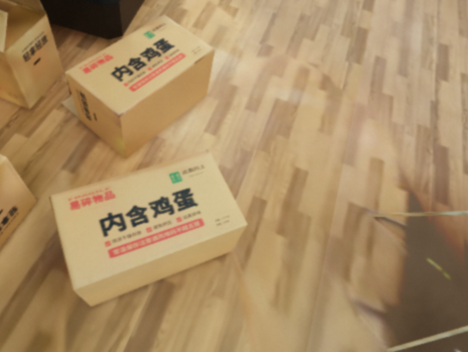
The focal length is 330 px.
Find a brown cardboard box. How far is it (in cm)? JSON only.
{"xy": [129, 76], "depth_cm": 143.7}
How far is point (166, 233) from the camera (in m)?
1.118
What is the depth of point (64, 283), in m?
1.300
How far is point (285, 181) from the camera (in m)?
1.637
